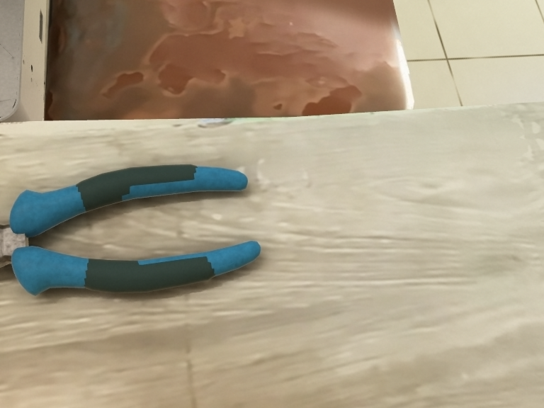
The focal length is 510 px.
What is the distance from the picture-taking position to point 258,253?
0.24 metres

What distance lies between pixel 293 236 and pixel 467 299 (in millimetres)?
98

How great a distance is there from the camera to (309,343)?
241mm

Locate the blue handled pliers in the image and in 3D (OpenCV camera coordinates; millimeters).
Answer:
(102, 190), at (-76, -6, 227)

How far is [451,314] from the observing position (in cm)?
26.0

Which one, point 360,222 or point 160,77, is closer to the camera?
point 360,222

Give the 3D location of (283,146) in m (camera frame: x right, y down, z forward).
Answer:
(0.006, -0.031, 0.271)

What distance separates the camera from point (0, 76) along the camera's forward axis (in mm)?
946

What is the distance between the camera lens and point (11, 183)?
0.24 metres

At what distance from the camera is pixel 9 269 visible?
0.22 m

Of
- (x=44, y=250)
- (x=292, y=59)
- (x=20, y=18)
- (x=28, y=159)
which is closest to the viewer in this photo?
(x=44, y=250)

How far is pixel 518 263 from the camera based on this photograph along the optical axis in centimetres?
27.8

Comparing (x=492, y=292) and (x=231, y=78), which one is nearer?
(x=492, y=292)

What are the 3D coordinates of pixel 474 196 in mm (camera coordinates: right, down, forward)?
(114, -4, 286)

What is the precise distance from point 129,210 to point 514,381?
0.21 metres

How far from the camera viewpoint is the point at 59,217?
0.22m

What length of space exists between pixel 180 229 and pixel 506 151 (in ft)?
0.64
